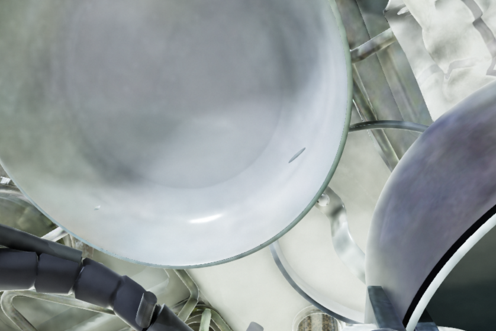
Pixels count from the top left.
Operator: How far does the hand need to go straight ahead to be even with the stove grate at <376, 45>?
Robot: 9.5 cm
